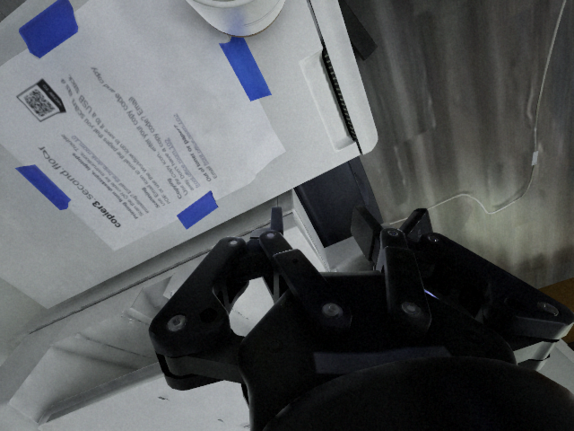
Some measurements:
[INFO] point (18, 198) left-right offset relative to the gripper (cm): 35 left
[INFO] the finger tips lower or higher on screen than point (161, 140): lower
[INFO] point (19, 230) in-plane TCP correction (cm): 37 left; 8 down
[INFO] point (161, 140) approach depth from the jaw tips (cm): 14
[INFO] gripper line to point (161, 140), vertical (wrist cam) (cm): 3 up
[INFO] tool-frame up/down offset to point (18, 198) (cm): 4 down
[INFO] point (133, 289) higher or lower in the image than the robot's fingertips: lower
